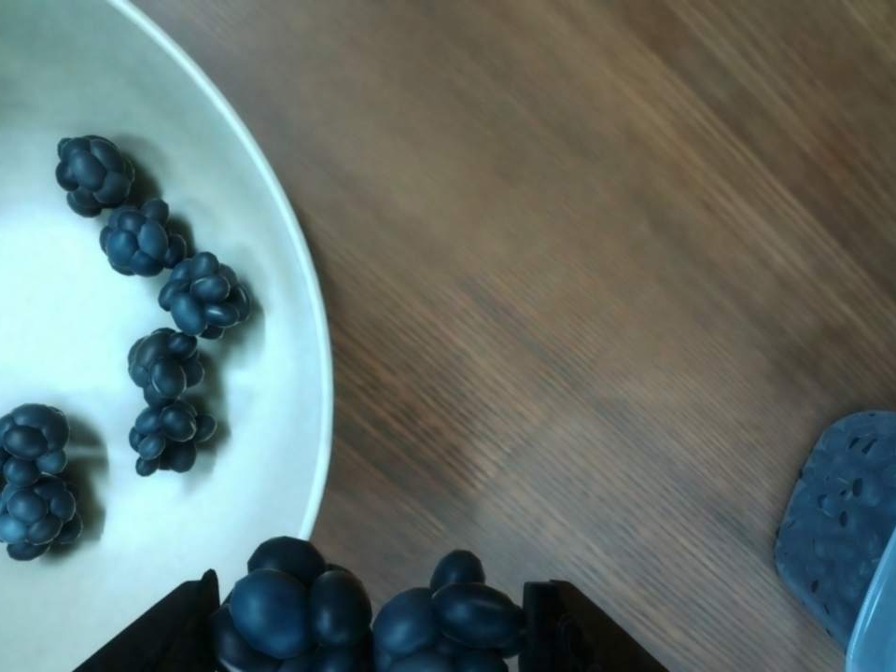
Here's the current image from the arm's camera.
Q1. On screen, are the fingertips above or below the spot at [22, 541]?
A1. In the photo, the fingertips are below the spot at [22, 541].

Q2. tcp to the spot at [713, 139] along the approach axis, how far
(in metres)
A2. 0.155 m more.

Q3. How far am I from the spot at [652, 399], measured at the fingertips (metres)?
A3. Roughly 0.171 m.

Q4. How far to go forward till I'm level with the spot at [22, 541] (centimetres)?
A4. Around 6.8 cm forward.

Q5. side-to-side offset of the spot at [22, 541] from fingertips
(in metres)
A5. Just about 0.094 m to the left.

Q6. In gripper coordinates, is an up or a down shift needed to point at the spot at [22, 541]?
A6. It's down.

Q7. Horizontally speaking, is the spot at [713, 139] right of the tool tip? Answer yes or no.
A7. Yes

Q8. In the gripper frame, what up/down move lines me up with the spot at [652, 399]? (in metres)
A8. The gripper should go 0.035 m down.

